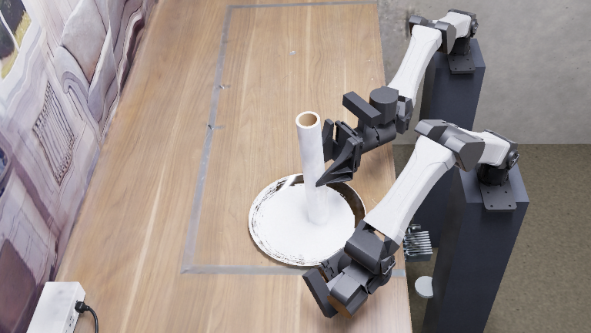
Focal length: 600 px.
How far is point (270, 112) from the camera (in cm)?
160.3
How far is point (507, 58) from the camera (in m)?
2.360
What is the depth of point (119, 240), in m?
1.332
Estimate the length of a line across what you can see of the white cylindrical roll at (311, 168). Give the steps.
Real size: about 4.5 cm
Opposite edges: (302, 169), (324, 167)
Size in the image = sqrt((324 - 302)^2 + (169 - 167)^2) = 22 px
